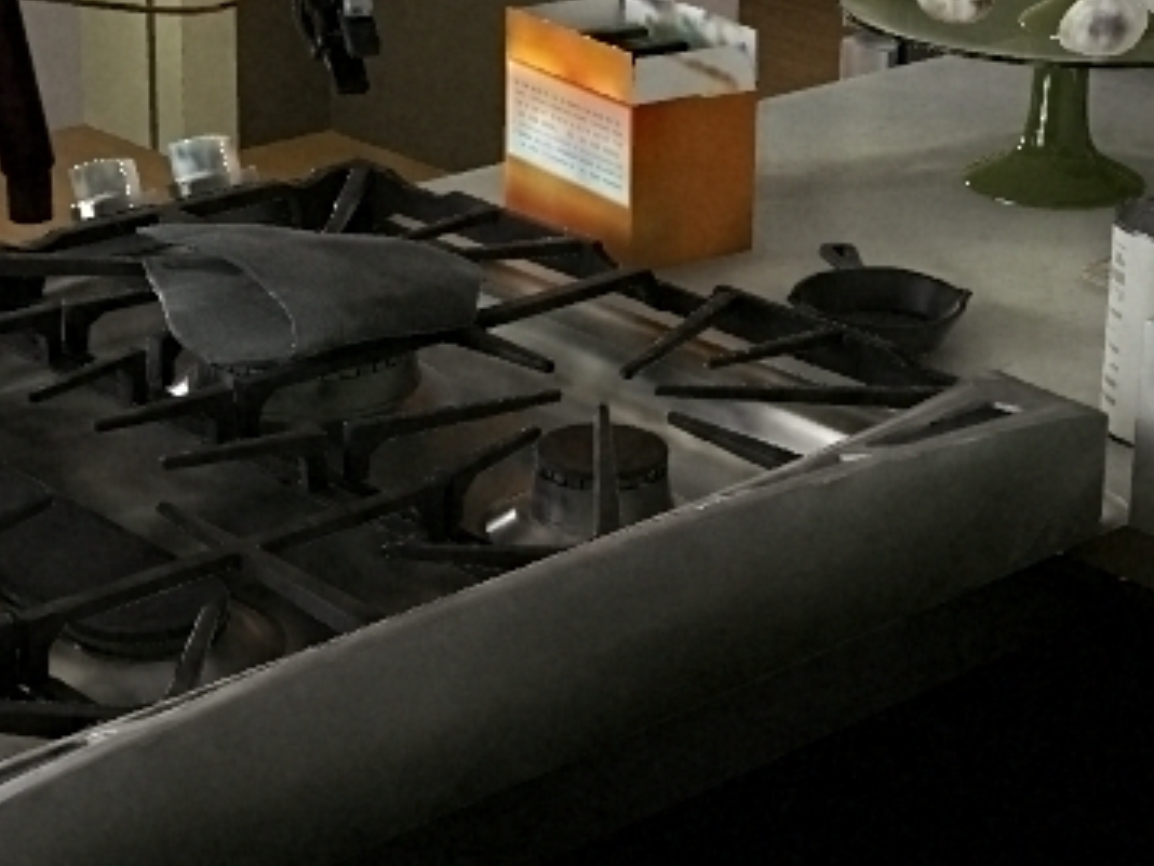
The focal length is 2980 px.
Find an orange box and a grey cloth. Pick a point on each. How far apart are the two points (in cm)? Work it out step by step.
Orange box: pixel (666, 160), depth ≈ 169.1 cm
Grey cloth: pixel (247, 290), depth ≈ 151.0 cm
Offset in the image plane ≈ 22.5 cm
Depth offset = 169.1 − 151.0 = 18.1 cm
Total distance = √(offset in the image plane² + depth offset²) = √(22.5² + 18.1²) = 28.9 cm
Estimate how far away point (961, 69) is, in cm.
215.2
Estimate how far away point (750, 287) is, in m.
1.688
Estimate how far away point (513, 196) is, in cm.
178.8
